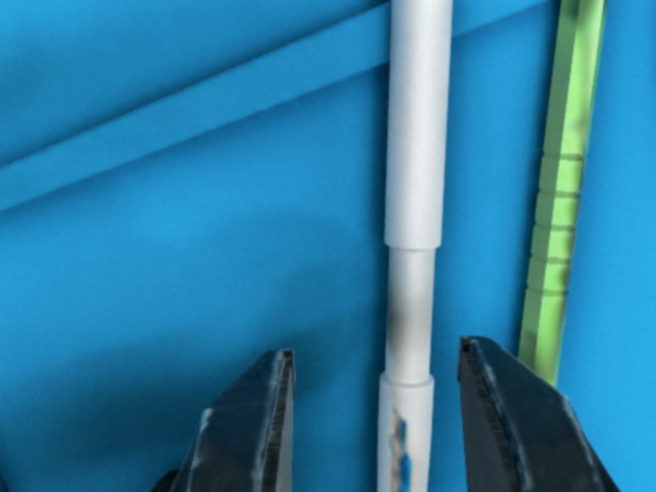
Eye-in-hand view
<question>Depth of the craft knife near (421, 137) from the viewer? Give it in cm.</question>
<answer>11.5 centimeters</answer>
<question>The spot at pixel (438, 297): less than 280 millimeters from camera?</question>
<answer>yep</answer>
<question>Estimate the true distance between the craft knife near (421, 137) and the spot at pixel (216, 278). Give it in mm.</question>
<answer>38 millimeters</answer>
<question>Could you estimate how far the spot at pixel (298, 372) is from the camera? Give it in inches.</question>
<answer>5.2 inches</answer>
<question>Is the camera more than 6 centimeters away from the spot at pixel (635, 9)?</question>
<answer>yep</answer>
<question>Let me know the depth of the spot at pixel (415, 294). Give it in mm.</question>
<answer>121 millimeters</answer>
